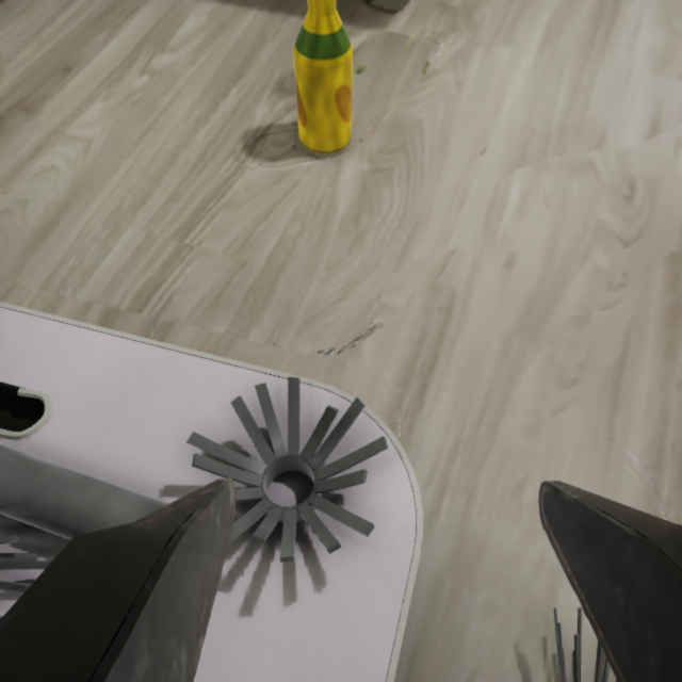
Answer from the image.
To point right at point (11, 312), I need to shift 16 cm left and 1 cm up.
The left/right gap between the gripper fingers and point (61, 334) measures 13 cm left.
The lateral shift required before the jaws line up with point (232, 431) is 5 cm left.
